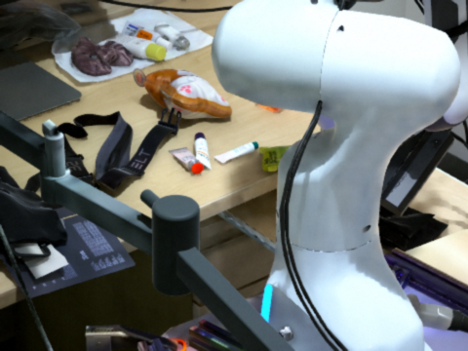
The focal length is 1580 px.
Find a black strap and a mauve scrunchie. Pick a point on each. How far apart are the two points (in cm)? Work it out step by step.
Black strap: pixel (110, 176), depth ≈ 217.7 cm
Mauve scrunchie: pixel (82, 50), depth ≈ 252.6 cm
Difference across the image ≈ 22.1 cm
Depth difference = 252.6 - 217.7 = 34.9 cm
Straight-line distance = √(difference across the image² + depth difference²) = √(22.1² + 34.9²) = 41.3 cm
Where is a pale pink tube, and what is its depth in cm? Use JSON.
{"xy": [185, 156], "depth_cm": 228.0}
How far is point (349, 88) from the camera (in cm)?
155.2
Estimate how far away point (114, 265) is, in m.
2.064
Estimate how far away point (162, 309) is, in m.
2.490
